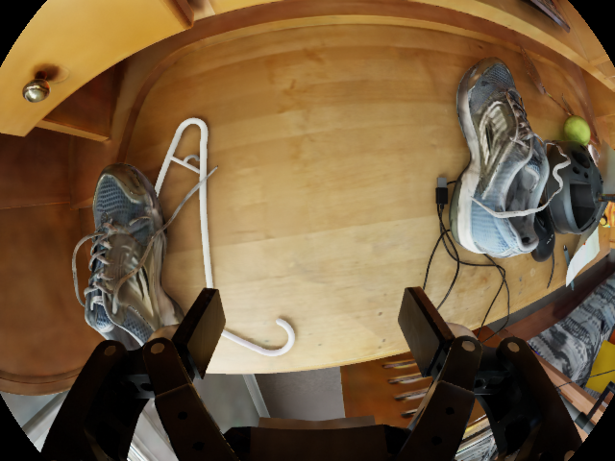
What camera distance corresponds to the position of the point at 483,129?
0.197 metres

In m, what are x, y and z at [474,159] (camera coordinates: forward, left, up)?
(0.229, -0.198, 0.084)

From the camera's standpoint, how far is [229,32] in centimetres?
21.6

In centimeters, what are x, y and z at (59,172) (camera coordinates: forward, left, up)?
(21.4, 37.5, 8.8)

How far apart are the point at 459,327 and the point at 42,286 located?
0.425 meters

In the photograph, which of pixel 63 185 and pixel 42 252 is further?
pixel 63 185

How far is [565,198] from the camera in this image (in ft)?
0.686

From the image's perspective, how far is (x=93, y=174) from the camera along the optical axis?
23.6 cm

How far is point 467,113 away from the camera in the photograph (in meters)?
0.222

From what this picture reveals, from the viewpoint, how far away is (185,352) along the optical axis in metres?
0.068

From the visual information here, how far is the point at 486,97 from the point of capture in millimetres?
189

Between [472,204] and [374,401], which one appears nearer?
[472,204]

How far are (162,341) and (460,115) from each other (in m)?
0.350

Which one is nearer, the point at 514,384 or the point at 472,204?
the point at 514,384

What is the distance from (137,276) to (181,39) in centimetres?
29.9

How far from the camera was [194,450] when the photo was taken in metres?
0.030

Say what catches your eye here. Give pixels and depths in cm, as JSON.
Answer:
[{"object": "grey blue shoe", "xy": [487, 93], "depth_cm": 18.8}, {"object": "black cable", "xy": [439, 197], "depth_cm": 25.2}, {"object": "white clothes hanger", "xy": [204, 147], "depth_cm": 24.5}]

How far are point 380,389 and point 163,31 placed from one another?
53.4 centimetres
